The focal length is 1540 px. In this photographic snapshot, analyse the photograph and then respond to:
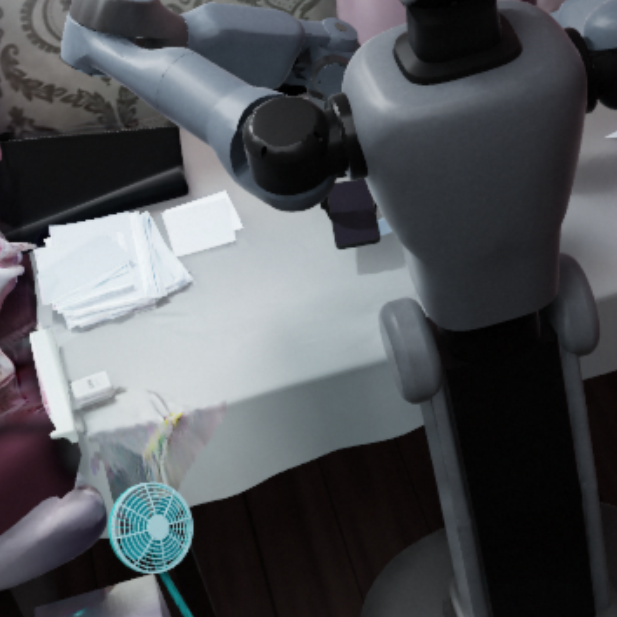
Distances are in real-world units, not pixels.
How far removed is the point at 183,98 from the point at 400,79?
27.8cm

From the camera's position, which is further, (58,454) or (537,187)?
(58,454)

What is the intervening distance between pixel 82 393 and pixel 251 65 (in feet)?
1.789

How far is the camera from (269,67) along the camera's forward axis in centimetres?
210.3

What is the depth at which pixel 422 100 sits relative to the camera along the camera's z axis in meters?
1.702

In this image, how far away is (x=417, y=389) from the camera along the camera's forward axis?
201.9 centimetres

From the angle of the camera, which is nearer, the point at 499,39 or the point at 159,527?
the point at 499,39

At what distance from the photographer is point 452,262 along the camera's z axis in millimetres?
1853

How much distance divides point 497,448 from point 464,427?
0.207 feet

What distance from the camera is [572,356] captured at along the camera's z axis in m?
2.053

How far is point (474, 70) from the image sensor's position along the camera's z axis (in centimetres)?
171.2

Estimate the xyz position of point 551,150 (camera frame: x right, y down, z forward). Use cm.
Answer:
(27.6, -17.9, 176.3)

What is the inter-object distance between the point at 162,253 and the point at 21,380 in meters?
0.321

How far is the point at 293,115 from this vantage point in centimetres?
176.8

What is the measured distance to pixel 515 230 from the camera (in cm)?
183.1

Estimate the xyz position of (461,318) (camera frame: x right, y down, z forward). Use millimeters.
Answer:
(191, 12, 1934)
